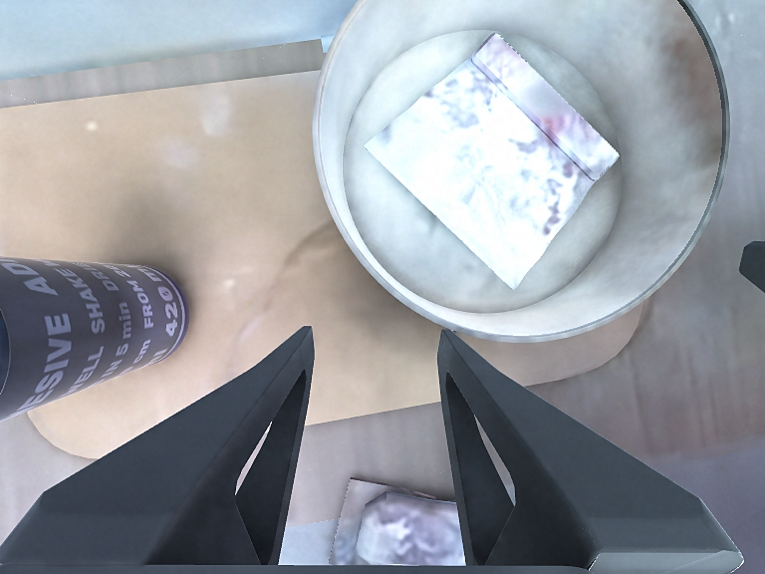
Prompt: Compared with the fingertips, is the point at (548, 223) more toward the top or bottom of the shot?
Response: top

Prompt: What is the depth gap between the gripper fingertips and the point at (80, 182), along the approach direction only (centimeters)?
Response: about 12.3 centimeters

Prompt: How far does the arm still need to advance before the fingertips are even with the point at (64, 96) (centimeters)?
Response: about 15.5 centimeters

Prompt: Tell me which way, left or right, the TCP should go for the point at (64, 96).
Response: left

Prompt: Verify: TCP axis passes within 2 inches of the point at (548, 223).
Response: no

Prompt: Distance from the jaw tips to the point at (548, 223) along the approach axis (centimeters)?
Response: about 9.7 centimeters

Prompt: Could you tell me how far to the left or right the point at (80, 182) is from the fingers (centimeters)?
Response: left 18.5 centimeters

